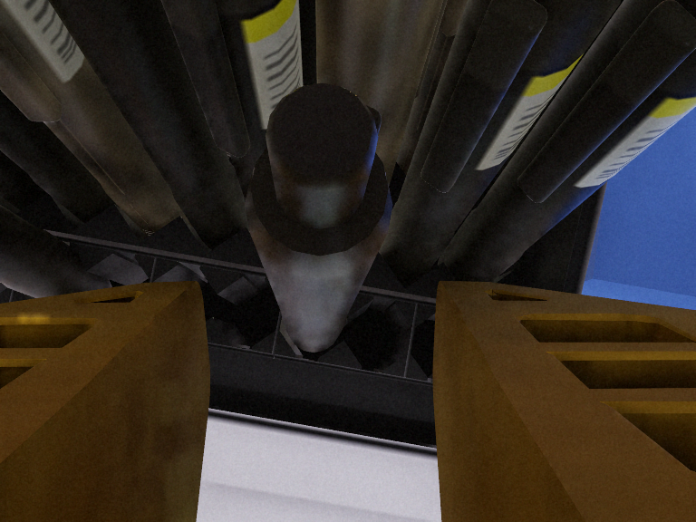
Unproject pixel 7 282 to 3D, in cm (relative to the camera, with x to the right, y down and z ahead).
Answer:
(-5.4, 0.3, 12.7)

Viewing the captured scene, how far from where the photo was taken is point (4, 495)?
0.03 meters

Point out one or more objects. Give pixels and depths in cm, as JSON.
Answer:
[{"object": "pen", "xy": [319, 179], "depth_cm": 4.1}]

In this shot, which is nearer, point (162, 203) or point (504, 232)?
point (504, 232)

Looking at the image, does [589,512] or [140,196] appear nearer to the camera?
[589,512]

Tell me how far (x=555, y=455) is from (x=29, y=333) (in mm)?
45

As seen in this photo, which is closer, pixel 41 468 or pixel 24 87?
pixel 41 468

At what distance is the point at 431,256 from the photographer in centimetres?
13.7

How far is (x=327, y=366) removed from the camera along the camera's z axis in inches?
5.79

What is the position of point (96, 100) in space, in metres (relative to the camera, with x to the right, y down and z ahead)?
(-0.031, -0.020, 0.099)

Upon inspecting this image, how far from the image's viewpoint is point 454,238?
14.5 cm

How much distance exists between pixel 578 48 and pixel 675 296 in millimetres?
103

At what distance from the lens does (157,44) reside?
0.08 meters

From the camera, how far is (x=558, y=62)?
63 mm

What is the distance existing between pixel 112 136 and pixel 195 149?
0.01 m

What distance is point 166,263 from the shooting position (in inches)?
5.86

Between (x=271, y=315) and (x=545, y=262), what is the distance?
0.07m

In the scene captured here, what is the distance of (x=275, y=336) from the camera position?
14.7 centimetres
